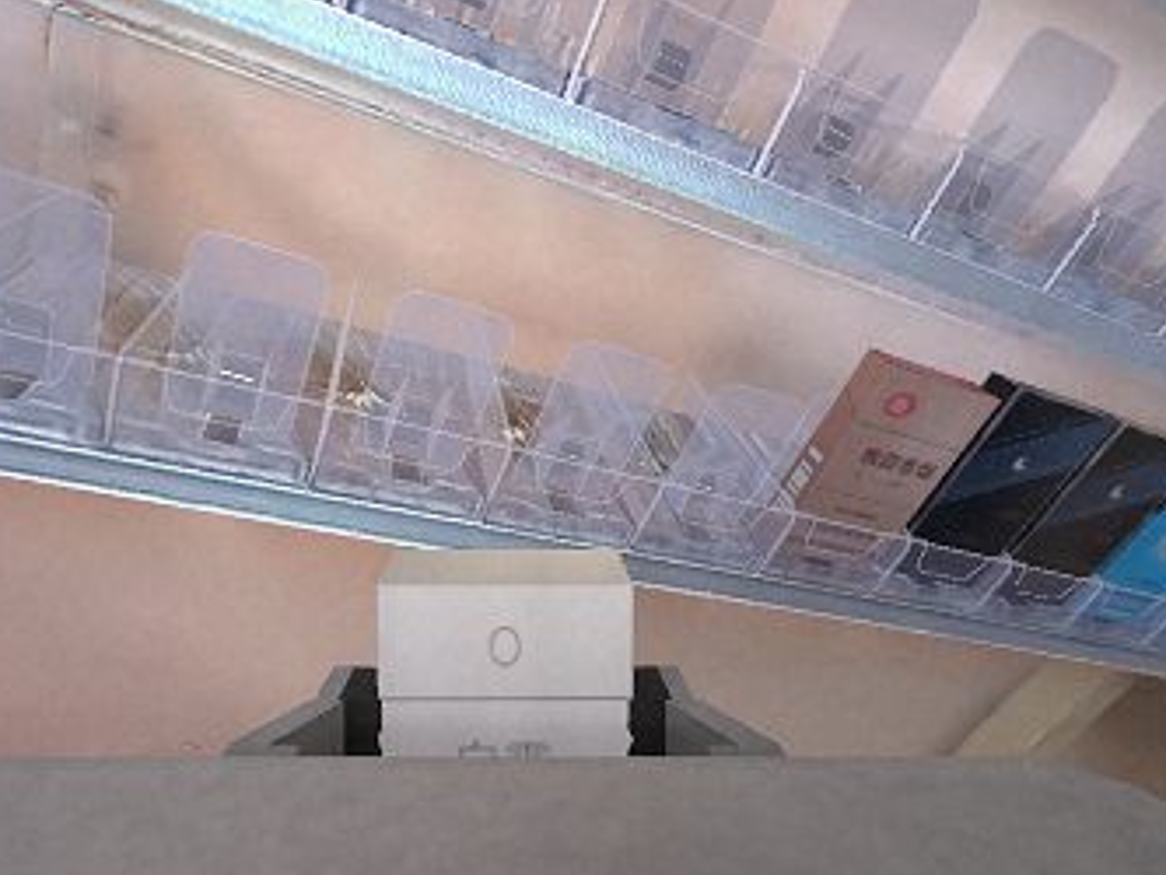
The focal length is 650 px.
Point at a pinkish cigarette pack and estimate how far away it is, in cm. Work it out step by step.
Location: (905, 456)
Opposite edges: (837, 521), (937, 371)
Span in pixels = √((937 - 837)² + (521 - 371)²) = 180 px
Real span ≈ 7.1 cm
Distance = focal length · real span / span in pixels = 650 · 7.1 / 180 = 25.6 cm
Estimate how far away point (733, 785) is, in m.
0.10
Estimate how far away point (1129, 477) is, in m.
0.28
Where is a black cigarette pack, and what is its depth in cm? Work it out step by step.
Location: (1111, 484)
Opposite edges: (1058, 573), (1157, 427)
Span in pixels = √((1157 - 1058)² + (573 - 427)²) = 176 px
Real span ≈ 7.9 cm
Distance = focal length · real span / span in pixels = 650 · 7.9 / 176 = 29.2 cm
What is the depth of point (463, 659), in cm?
14.0
